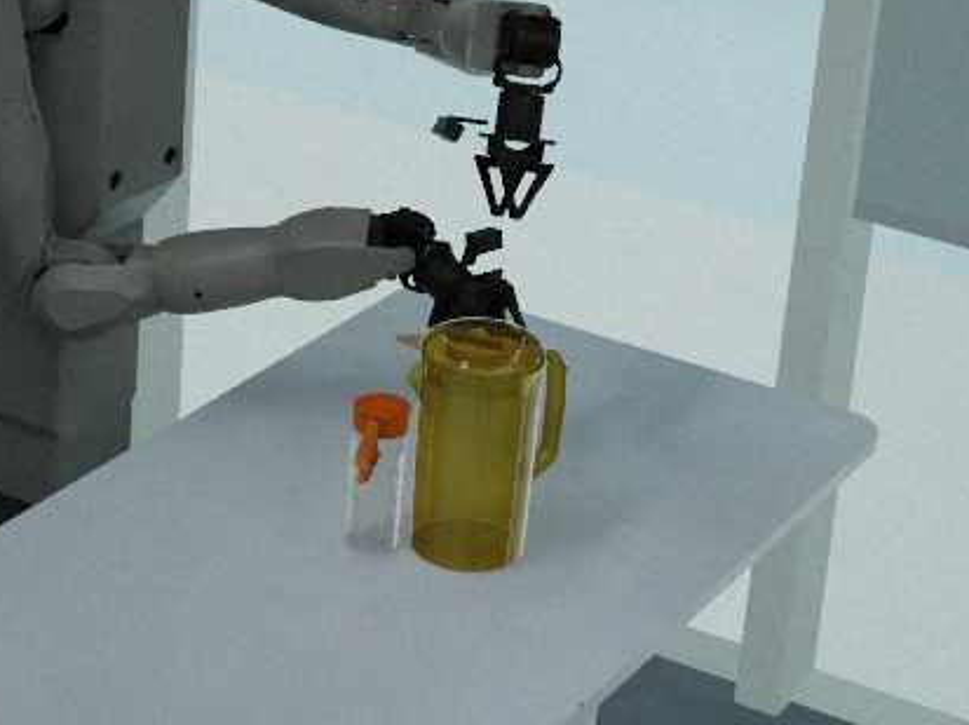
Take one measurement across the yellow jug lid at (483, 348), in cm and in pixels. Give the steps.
True size ≈ 15.2 cm
Endpoints: (415, 348), (544, 348)
Size in the image = 544 − 415 = 129 px
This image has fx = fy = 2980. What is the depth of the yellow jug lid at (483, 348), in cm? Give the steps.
Distance = focal length × true size ÷ size in the image = 2980 × 15.2 ÷ 129 = 351.1 cm
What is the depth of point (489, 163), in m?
3.69
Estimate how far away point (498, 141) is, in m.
3.64
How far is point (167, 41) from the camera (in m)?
3.89
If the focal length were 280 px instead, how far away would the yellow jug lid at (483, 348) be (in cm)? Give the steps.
Distance = focal length × true size ÷ size in the image = 280 × 15.2 ÷ 129 = 33.0 cm
